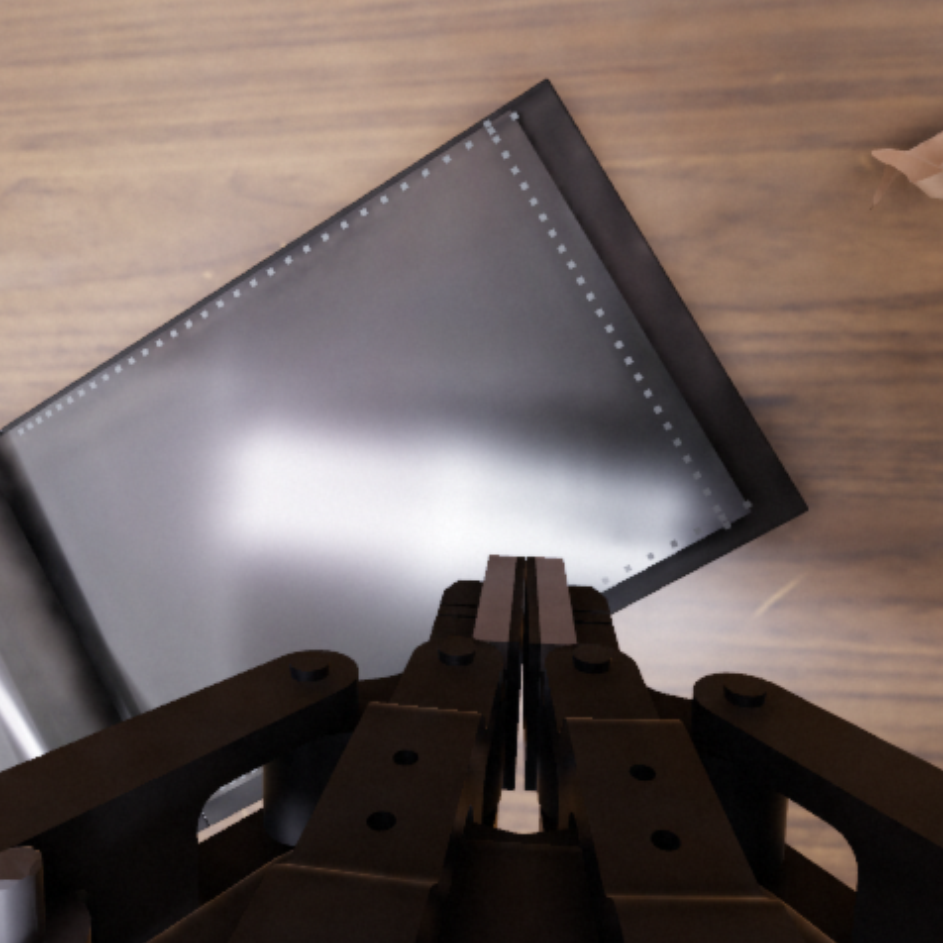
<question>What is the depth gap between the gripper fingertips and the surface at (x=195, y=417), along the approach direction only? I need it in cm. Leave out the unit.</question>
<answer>7.0</answer>
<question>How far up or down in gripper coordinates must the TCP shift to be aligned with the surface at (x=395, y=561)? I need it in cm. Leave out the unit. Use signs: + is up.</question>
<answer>-1.3</answer>
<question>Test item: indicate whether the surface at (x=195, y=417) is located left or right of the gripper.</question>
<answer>left</answer>
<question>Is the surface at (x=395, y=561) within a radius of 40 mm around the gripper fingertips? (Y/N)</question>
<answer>N</answer>
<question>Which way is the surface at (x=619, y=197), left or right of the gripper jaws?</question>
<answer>right</answer>
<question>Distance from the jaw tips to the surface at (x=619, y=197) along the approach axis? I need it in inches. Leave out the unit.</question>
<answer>2.7</answer>
